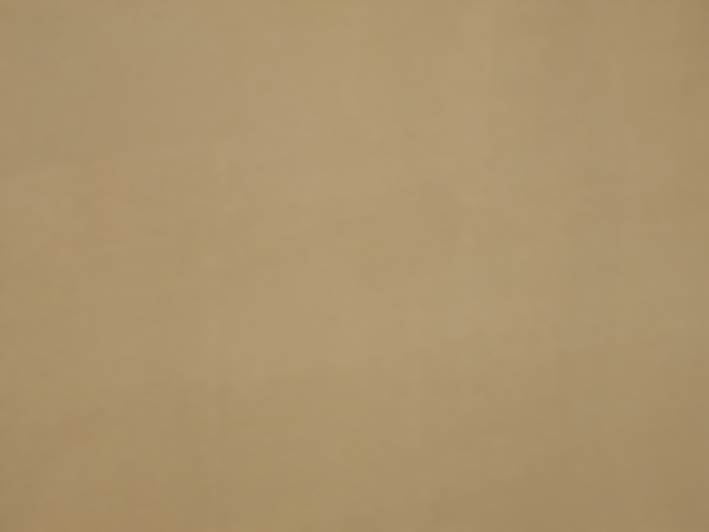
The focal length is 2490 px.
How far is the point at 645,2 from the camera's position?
0.374 m

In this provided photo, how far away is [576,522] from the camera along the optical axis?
15.69 inches

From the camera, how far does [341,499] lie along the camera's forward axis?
375 mm

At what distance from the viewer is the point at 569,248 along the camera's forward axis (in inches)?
15.00

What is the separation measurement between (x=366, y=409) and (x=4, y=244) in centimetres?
6.6

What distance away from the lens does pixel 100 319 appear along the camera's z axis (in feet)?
1.131

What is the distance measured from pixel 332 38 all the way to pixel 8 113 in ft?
0.161

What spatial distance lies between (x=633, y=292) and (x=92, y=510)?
94 millimetres

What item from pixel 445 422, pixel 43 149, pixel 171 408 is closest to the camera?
pixel 43 149

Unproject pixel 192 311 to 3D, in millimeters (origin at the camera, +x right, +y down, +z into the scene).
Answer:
(-23, 7, 352)

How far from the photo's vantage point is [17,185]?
33.2cm

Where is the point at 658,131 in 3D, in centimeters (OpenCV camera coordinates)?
(4.7, -2.1, 38.2)

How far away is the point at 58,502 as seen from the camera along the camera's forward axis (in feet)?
1.150

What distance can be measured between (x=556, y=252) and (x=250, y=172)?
5.6cm

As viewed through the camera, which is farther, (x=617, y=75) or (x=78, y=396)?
(x=617, y=75)

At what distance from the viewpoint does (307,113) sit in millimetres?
351

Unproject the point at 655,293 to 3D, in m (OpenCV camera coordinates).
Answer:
(0.047, 0.004, 0.392)

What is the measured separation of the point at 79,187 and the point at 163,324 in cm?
2.5

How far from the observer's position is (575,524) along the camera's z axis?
0.399 metres

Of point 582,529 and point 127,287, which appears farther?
point 582,529

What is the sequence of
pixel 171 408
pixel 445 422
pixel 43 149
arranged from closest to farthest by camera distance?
pixel 43 149 → pixel 171 408 → pixel 445 422

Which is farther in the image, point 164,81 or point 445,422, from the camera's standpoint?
point 445,422

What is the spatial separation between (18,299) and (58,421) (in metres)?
0.020
